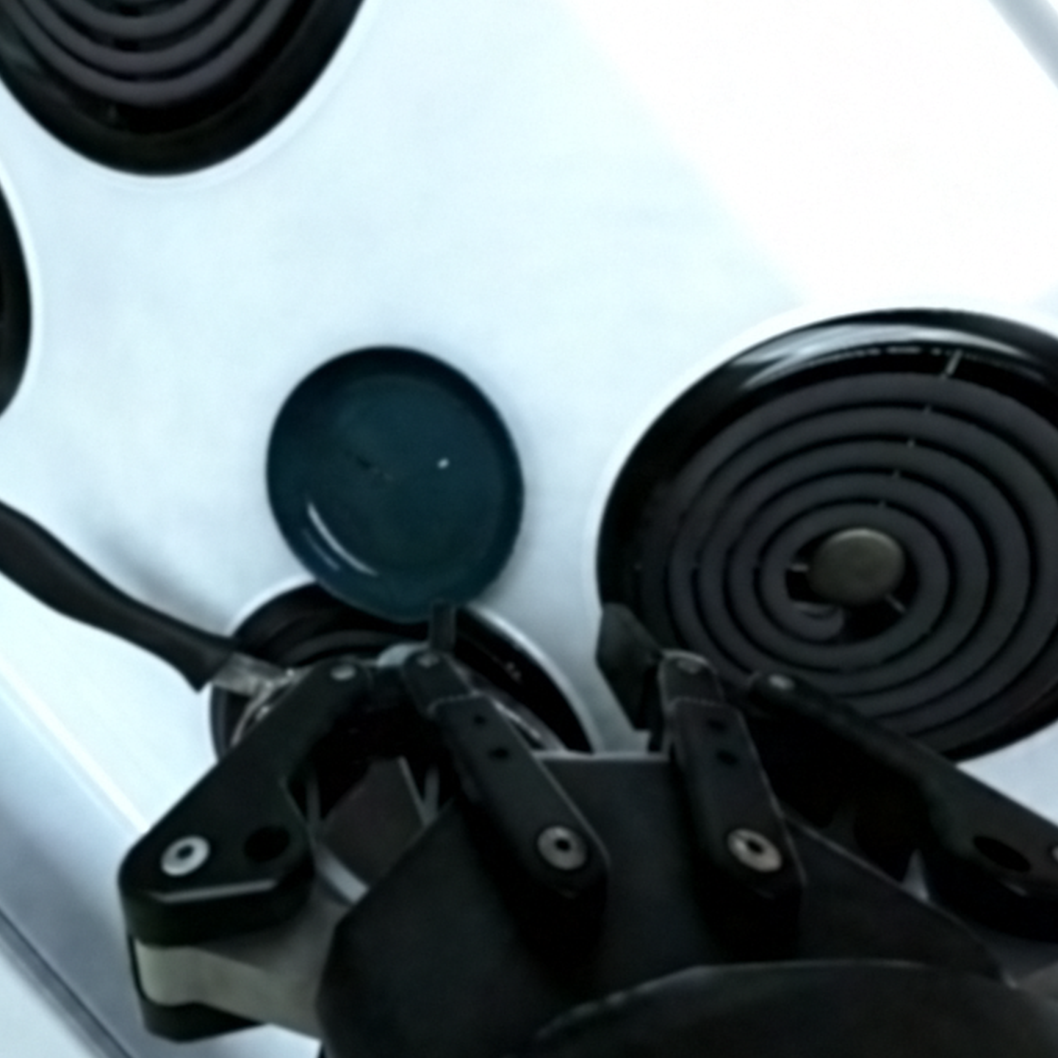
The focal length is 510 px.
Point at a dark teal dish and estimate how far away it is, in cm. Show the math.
Pixel: (360, 489)
Opposite edges: (274, 419), (517, 541)
Size in the image = sqrt((517 - 274)^2 + (541 - 419)^2) = 272 px
True size: about 12.7 cm
Depth = focal length * true size / size in the image = 510 * 12.7 / 272 = 23.8 cm
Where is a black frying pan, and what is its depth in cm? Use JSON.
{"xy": [97, 604], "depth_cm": 21.7}
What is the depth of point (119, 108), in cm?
24.2
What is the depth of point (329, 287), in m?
0.234
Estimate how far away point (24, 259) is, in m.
0.276
